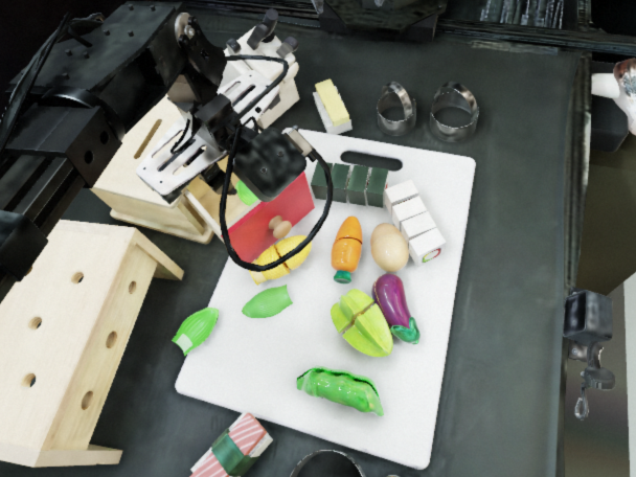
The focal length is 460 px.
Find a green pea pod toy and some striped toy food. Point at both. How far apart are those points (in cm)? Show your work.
Green pea pod toy: pixel (313, 386), depth ≈ 45.6 cm
Striped toy food: pixel (230, 462), depth ≈ 43.0 cm
Offset in the image plane ≈ 9.5 cm
Depth offset = 45.6 - 43.0 = 2.6 cm
Total distance = √(offset in the image plane² + depth offset²) = √(9.5² + 2.6²) = 9.8 cm
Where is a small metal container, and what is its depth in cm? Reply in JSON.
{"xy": [406, 100], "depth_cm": 60.6}
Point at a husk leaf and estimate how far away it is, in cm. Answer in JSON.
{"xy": [195, 325], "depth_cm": 52.9}
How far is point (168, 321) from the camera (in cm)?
54.7
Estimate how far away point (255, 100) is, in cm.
37.9
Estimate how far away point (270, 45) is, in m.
0.60
